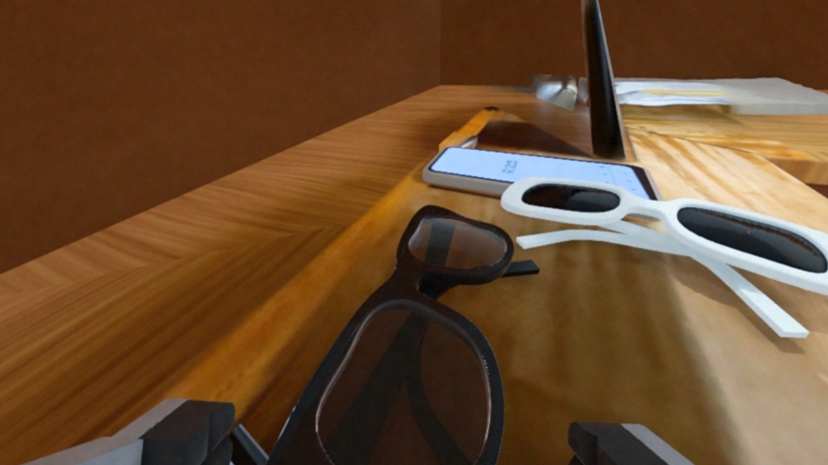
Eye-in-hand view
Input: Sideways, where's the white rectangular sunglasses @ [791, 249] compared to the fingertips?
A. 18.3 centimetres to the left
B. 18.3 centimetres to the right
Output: B
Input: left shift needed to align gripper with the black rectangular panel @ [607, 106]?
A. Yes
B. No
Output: B
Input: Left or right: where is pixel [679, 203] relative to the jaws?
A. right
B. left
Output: A
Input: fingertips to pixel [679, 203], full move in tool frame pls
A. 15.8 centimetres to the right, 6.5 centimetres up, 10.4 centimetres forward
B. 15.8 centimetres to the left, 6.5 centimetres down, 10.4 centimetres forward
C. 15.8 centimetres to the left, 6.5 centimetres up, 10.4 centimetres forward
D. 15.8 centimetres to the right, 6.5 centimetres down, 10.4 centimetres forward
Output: A
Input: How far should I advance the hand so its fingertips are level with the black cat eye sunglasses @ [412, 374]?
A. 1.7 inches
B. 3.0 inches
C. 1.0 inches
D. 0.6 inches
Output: C
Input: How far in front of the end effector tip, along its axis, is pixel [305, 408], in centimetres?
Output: 1.7 centimetres
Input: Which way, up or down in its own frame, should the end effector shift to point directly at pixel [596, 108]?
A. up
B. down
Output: A
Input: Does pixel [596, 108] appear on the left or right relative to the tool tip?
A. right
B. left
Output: A
